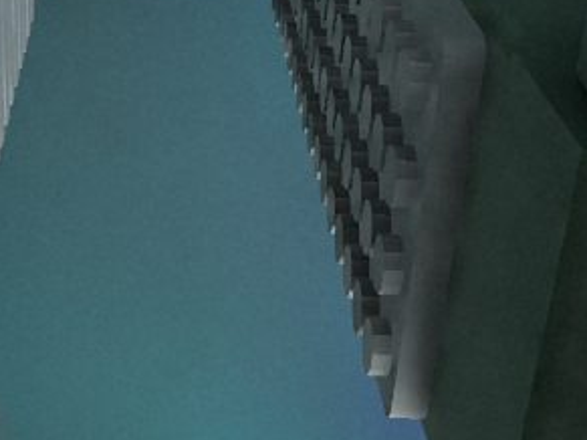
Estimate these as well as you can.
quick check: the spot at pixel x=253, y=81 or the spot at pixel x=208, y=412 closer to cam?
the spot at pixel x=253, y=81

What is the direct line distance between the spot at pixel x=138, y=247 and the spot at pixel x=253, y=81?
3.6 centimeters

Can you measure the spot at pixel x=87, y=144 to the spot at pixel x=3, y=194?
1.7 centimeters

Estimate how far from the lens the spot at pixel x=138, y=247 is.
21.9 centimeters

